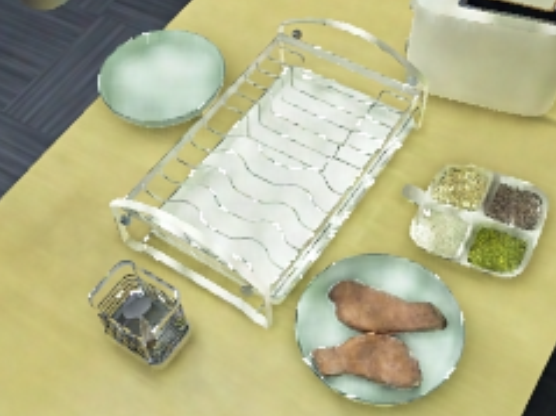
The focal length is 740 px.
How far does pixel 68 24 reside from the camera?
2482mm

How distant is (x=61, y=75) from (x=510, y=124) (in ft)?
5.28

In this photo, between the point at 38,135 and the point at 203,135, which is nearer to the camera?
the point at 203,135

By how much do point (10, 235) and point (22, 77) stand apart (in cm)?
141.8

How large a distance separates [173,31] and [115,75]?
126 millimetres

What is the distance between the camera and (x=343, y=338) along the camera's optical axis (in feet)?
3.12

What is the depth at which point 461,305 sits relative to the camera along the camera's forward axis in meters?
0.98

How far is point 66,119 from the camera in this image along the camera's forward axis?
2227 millimetres

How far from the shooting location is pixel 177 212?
1.07 metres

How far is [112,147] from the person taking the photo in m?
1.17

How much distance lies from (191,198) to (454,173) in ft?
1.25

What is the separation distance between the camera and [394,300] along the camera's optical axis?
0.97m

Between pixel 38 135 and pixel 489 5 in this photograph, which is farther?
pixel 38 135

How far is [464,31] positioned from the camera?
106.6 centimetres

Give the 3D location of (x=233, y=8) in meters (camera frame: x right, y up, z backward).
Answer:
(-0.083, 0.359, -1.344)

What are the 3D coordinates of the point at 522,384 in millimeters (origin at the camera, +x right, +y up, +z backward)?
(293, -215, -915)
